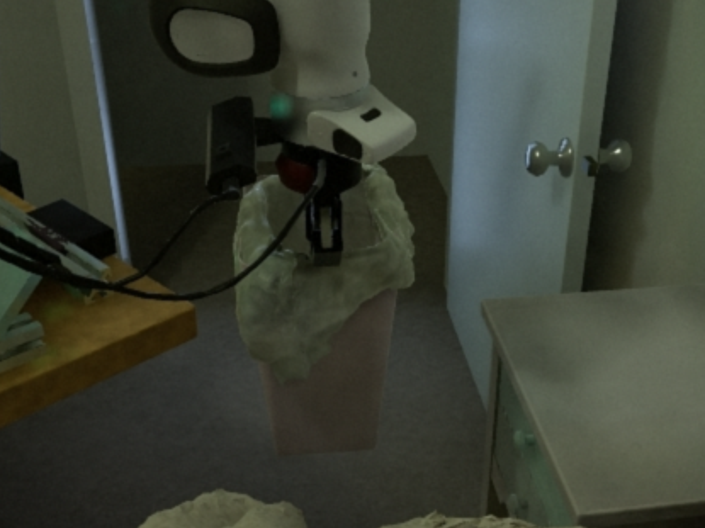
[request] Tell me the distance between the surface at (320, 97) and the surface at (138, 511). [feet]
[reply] 4.2
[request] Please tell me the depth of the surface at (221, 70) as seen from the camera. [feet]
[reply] 2.5
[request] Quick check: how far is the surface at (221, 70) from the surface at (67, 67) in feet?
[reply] 4.7
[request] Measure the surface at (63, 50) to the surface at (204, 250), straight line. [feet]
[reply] 2.9
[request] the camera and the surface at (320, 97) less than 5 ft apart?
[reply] Yep
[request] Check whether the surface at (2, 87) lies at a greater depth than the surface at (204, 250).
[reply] Nope
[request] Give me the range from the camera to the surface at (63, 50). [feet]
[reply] 6.7
